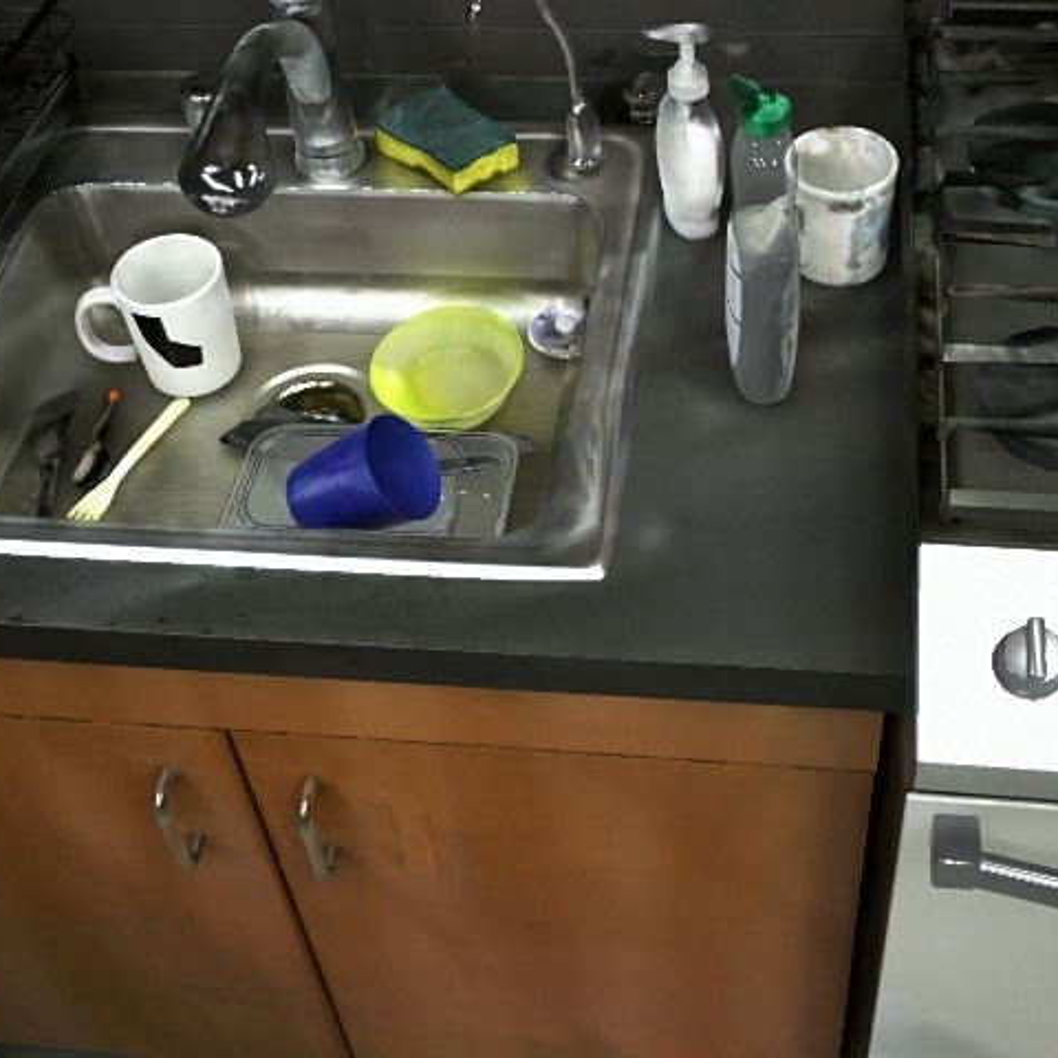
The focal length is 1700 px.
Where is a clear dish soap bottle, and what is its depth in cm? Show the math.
Pixel: (776, 270)
Edge pixels: (727, 239), (797, 239)
Span in pixels = 797 - 727 = 70 px
Actual span: about 4.5 cm
Distance from the camera = focal length * actual span / span in pixels = 1700 * 4.5 / 70 = 109.3 cm
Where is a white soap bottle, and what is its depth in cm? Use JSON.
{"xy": [699, 137], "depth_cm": 122.2}
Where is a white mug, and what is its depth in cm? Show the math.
Pixel: (192, 329)
Edge pixels: (79, 337), (231, 305)
Span in pixels = sqrt((231 - 79)^2 + (337 - 305)^2) = 155 px
Actual span: about 13.0 cm
Distance from the camera = focal length * actual span / span in pixels = 1700 * 13.0 / 155 = 142.6 cm
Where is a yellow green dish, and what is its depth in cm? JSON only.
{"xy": [452, 364], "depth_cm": 139.6}
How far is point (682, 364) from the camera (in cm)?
120.8
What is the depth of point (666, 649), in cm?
104.2
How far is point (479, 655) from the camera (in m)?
1.05
